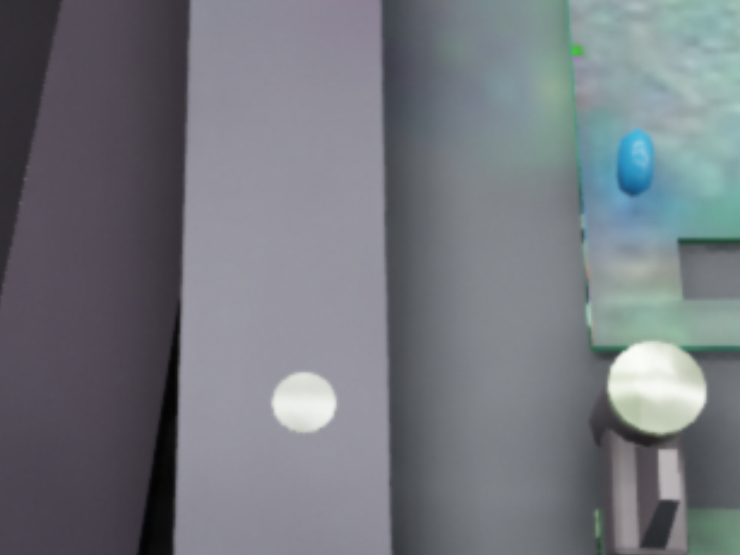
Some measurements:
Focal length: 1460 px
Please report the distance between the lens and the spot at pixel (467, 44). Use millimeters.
Close to 166 mm.
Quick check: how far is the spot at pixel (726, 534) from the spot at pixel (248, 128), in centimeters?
Around 6 cm.
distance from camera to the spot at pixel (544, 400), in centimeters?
I'd estimate 15 cm.
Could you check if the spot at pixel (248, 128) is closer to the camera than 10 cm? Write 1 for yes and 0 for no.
0
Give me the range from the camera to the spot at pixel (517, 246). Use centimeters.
It's 16 cm away.
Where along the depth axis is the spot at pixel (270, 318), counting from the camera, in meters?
Around 0.14 m.
